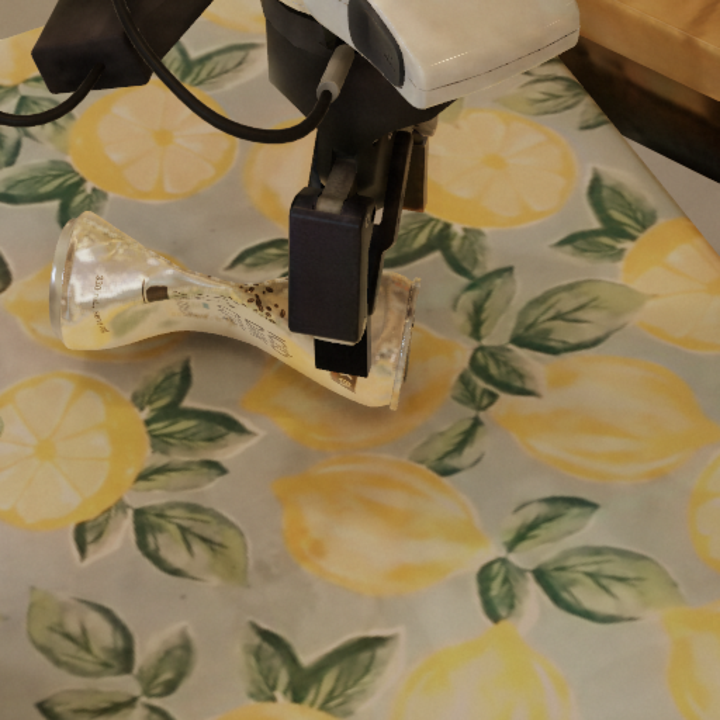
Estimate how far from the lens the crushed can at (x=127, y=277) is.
42.0 inches from the camera.
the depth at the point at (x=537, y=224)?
Maybe 46.5 inches.
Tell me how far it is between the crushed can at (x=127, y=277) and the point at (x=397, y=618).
approx 6.7 inches
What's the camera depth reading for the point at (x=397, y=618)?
40.9 inches, roughly.
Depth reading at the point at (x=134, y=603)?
41.2 inches from the camera.
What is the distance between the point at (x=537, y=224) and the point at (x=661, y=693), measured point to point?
It comes to 9.8 inches.
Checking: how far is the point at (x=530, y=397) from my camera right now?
The point at (x=530, y=397) sits about 43.8 inches away.
